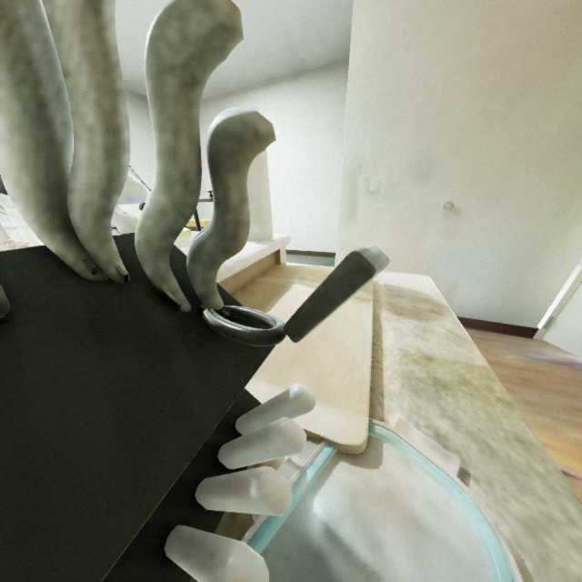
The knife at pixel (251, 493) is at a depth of 7.4 cm.
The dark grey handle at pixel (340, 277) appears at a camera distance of 5.2 cm.
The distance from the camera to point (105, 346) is 8.0 cm.
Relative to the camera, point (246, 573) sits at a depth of 5.7 cm.
